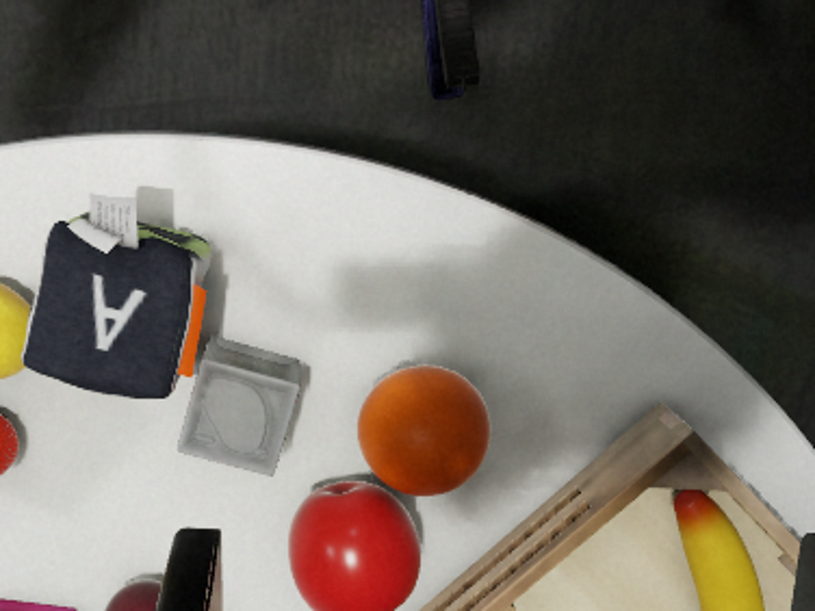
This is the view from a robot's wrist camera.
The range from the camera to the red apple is 55.7 centimeters.
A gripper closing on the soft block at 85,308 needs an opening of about 8.1 centimeters.
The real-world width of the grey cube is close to 5.4 centimeters.
